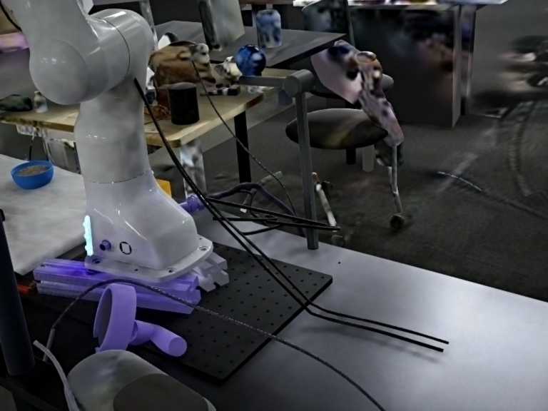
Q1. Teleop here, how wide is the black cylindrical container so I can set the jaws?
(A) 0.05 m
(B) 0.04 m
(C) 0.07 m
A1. C

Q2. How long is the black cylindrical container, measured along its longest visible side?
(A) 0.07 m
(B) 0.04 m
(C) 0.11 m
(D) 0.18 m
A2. C

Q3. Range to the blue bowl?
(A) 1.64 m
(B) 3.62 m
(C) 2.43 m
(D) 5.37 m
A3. A

